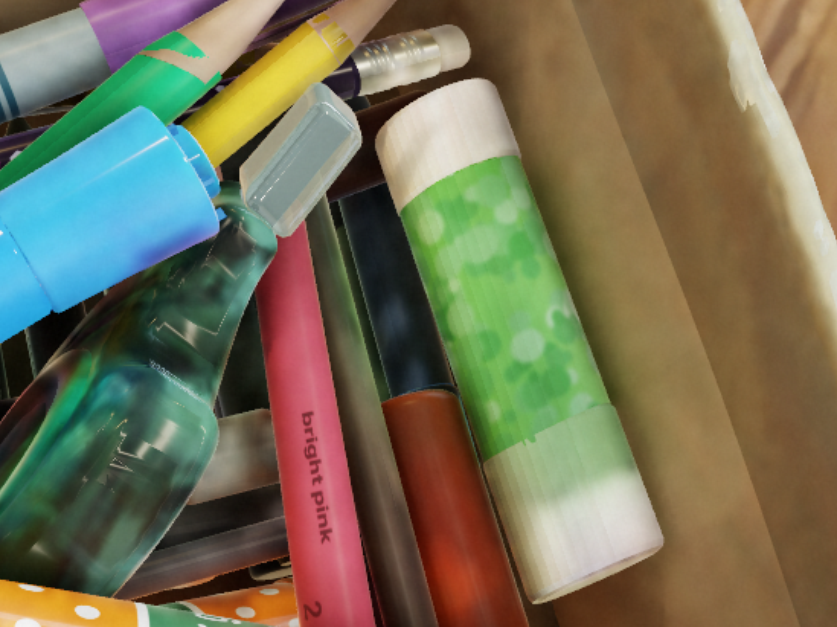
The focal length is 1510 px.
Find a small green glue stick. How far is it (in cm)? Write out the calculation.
Position in the image: (537, 327)
Endpoints: (430, 93), (542, 419)
Apparent size = sqrt((542 - 430)**2 + (419 - 93)**2) = 345 px
True size ~ 4.9 cm
Depth = focal length * true size / apparent size = 1510 * 4.9 / 345 = 21.4 cm
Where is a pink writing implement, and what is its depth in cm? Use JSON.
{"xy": [328, 498], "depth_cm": 19.3}
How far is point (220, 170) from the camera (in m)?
0.201
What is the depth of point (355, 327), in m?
0.205
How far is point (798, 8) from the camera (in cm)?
29.4
